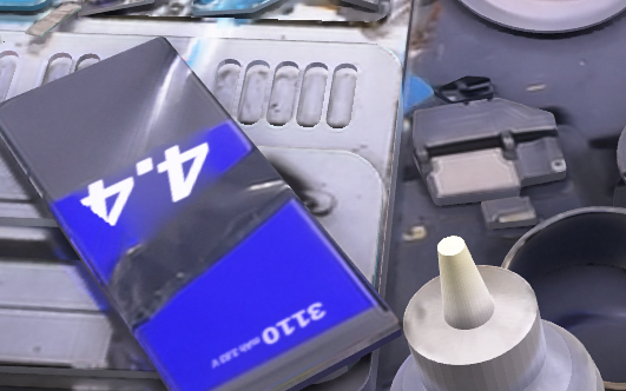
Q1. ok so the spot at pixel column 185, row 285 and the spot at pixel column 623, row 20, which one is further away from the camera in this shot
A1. the spot at pixel column 623, row 20

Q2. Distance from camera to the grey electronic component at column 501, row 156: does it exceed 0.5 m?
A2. no

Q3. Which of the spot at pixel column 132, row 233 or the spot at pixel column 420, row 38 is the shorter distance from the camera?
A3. the spot at pixel column 132, row 233

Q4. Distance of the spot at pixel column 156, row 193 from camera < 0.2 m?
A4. no

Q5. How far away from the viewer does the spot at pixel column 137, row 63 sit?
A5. 0.383 m

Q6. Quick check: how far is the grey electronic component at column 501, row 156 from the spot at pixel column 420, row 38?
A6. 0.045 m

